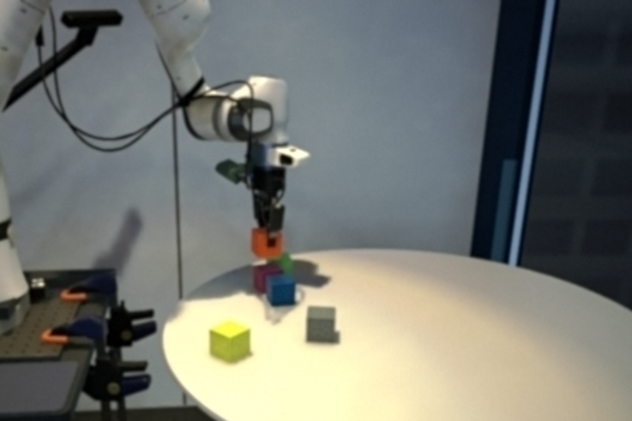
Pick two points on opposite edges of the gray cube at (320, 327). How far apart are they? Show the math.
True span: about 7.0 cm
Opposite edges: (320, 306), (320, 342)
Span in pixels = 342 - 306 = 36 px
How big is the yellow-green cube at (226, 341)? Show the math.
True span: about 7.4 cm
Opposite edges: (209, 341), (250, 341)
Span in pixels = 250 - 209 = 41 px
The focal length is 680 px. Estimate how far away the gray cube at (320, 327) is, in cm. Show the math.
Depth = focal length * true span / span in pixels = 680 * 7.0 / 36 = 132.2 cm
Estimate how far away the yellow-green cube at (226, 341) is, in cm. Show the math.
Depth = focal length * true span / span in pixels = 680 * 7.4 / 41 = 122.7 cm
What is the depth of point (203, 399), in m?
1.097
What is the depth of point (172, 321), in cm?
138.1
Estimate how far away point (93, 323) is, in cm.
113.4
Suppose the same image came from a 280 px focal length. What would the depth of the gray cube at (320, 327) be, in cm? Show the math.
Depth = focal length * true span / span in pixels = 280 * 7.0 / 36 = 54.4 cm
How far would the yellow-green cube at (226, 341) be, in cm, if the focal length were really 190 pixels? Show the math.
Depth = focal length * true span / span in pixels = 190 * 7.4 / 41 = 34.3 cm
